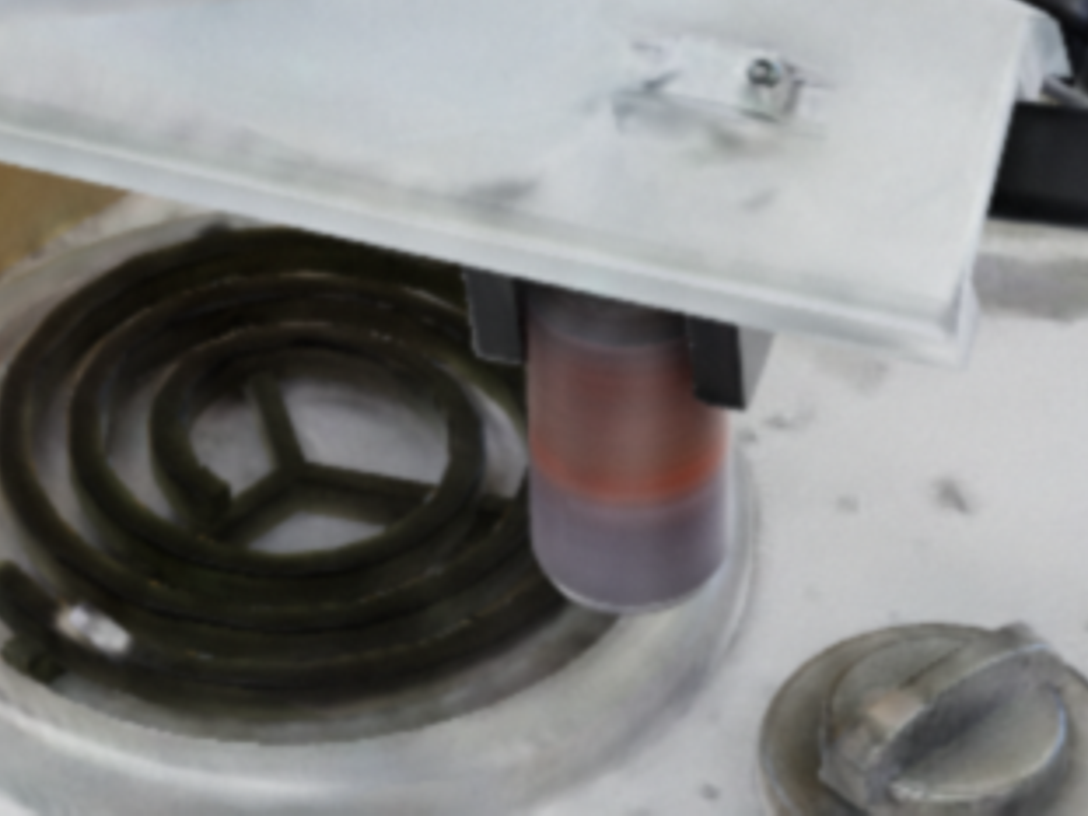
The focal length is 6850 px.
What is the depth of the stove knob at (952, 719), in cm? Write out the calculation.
Real span ≈ 3.5 cm
Edge pixels: (822, 719), (1067, 719)
Span in pixels = 1067 − 822 = 245 px
Distance from the camera = focal length × real span / span in pixels = 6850 × 3.5 / 245 = 97.9 cm
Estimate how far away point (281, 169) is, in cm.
71.5
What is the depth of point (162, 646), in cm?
97.3
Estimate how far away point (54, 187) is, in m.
1.07
